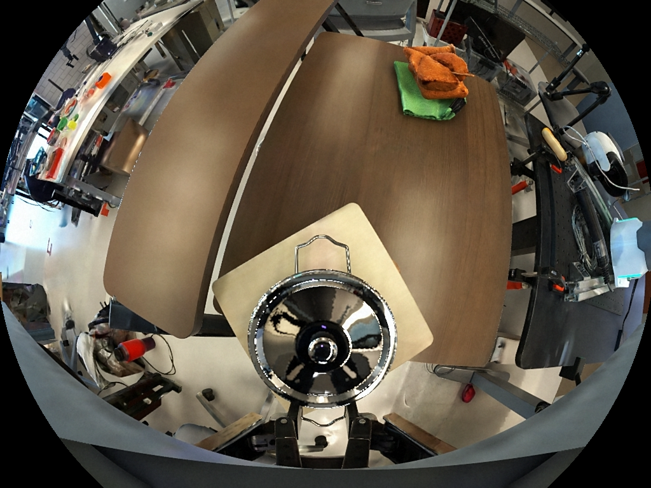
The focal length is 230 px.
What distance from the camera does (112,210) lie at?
103.8cm

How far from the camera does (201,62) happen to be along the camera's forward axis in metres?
0.210

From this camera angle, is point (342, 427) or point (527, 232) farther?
point (342, 427)

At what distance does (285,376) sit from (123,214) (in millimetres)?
235

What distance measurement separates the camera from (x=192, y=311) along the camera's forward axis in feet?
0.541

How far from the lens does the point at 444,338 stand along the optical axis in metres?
0.281

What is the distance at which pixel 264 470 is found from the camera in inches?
0.38

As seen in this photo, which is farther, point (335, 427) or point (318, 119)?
point (335, 427)

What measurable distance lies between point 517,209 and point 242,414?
1976 millimetres

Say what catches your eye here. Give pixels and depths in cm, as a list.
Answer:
- red bottle (130,351): 71.4 cm
- orange cloth (449,71): 26.7 cm
- green cloth (406,84): 33.5 cm
- black cylinder (576,229): 27.9 cm
- silver metal pot (346,249): 14.9 cm

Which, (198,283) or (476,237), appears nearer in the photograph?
(198,283)

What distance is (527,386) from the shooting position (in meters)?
0.887

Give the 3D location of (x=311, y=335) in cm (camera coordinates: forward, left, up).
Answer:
(13.5, 0.9, -5.8)

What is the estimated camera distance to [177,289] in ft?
0.550

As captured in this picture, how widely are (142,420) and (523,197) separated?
2.962 metres

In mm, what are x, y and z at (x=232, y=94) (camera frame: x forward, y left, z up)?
(196, 102, 163)

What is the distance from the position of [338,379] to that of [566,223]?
0.552 metres

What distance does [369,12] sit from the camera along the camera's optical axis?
58.0 cm
